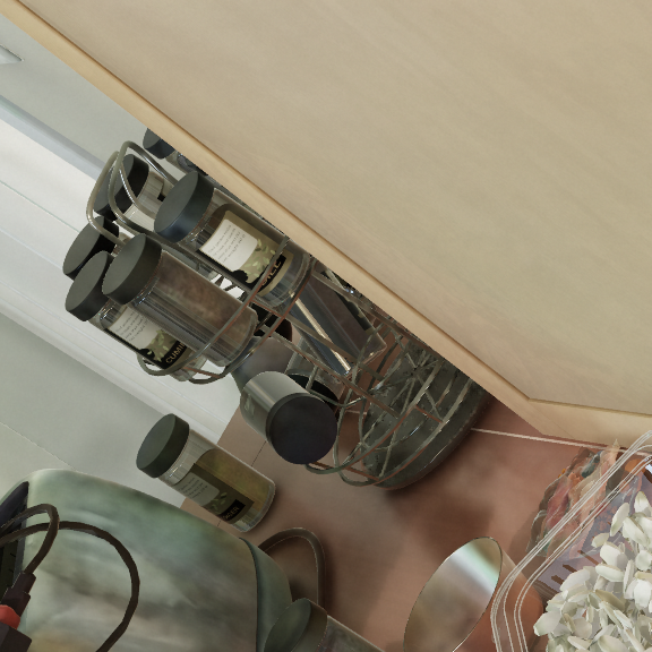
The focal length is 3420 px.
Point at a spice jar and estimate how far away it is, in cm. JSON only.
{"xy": [178, 451], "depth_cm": 225.5}
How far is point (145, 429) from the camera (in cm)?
364.7
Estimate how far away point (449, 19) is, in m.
1.417
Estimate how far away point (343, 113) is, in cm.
164.6
